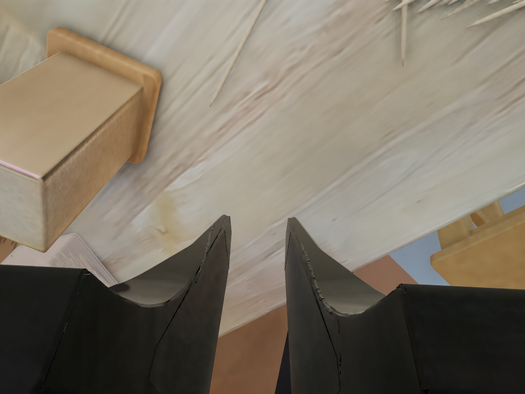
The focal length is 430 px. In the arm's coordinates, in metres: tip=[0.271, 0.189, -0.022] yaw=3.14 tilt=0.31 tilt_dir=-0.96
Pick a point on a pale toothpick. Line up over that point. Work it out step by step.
Pale toothpick: pixel (248, 31)
Where the gripper would land: (292, 117)
Error right in the image ≈ -0.021 m
Error up in the image ≈ 0.038 m
Image right, in the arm's axes = (cos(yaw), sin(yaw)) = (cos(3.14), sin(3.14)) = (-1.000, 0.002)
Image up, in the arm's axes = (-sin(yaw), cos(yaw)) = (-0.002, -1.000)
Move = error right × image right + error up × image up = -0.021 × (-1.000, 0.002) + 0.038 × (-0.002, -1.000) = (0.021, -0.038) m
New position = tip + move = (0.271, 0.189) + (0.021, -0.038) = (0.292, 0.151) m
Distance to move = √(0.021² + (-0.038)²) = 0.043 m
Lined up before the move (within 0.02 m)? 0.043 ≥ 0.02, so no
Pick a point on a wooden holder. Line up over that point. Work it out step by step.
Wooden holder: pixel (55, 43)
Where the gripper would land: (292, 117)
Error right in the image ≈ -0.112 m
Error up in the image ≈ 0.027 m
Image right, in the arm's axes = (cos(yaw), sin(yaw)) = (cos(3.14), sin(3.14)) = (-1.000, 0.002)
Image up, in the arm's axes = (-sin(yaw), cos(yaw)) = (-0.002, -1.000)
Move = error right × image right + error up × image up = -0.112 × (-1.000, 0.002) + 0.027 × (-0.002, -1.000) = (0.112, -0.027) m
New position = tip + move = (0.271, 0.189) + (0.112, -0.027) = (0.383, 0.162) m
Distance to move = √(0.112² + (-0.027)²) = 0.115 m
Lined up before the move (within 0.02 m)? 0.115 ≥ 0.02, so no
